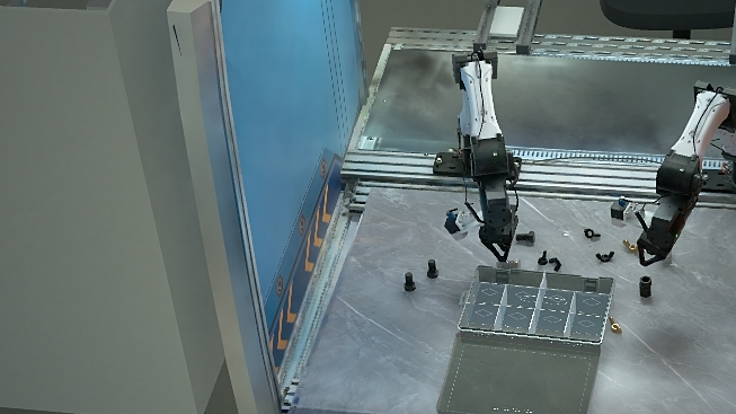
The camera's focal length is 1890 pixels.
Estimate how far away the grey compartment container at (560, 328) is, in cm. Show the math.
Real span ≈ 30.1 cm
Edges: (455, 337), (600, 355)
Apparent span = √((600 - 455)² + (355 - 337)²) = 146 px
Depth = focal length · real span / apparent span = 1890 · 30.1 / 146 = 389.7 cm
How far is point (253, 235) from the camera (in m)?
3.716
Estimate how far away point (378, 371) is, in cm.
386.3
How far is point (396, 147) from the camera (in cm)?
442.4
